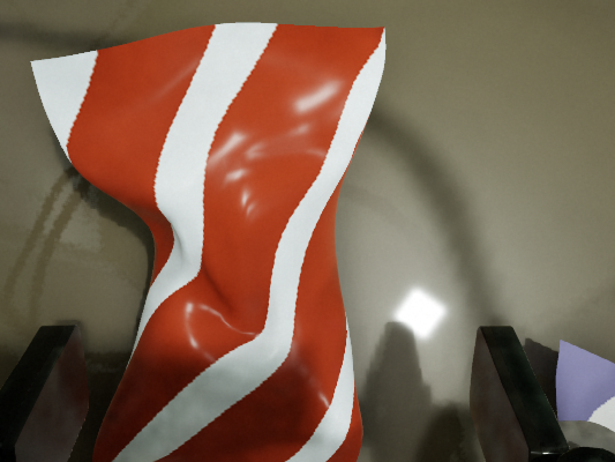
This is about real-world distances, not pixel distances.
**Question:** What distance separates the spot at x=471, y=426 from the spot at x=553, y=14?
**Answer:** About 121 millimeters.

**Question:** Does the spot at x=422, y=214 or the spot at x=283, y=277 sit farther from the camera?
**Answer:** The spot at x=422, y=214.

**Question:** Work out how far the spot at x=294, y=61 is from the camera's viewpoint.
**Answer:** About 145 millimeters.

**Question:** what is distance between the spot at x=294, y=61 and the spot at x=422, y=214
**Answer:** About 68 millimeters.

